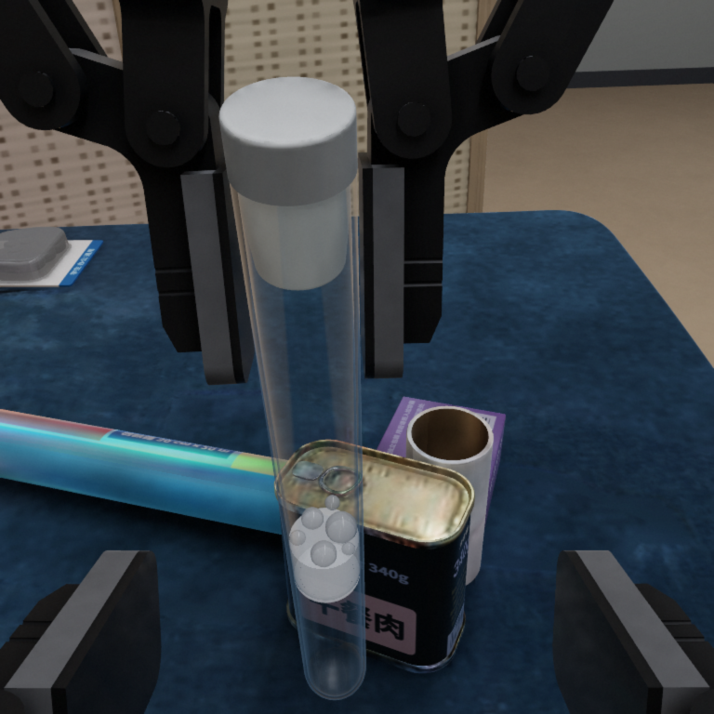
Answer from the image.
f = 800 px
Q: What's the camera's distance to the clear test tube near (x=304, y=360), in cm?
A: 14.5 cm
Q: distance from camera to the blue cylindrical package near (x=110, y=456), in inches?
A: 19.4 in
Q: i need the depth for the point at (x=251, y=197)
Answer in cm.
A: 12.2 cm
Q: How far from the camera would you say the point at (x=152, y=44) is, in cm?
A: 11.8 cm
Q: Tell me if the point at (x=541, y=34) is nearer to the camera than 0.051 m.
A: no
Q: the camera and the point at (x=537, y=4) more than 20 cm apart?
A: no
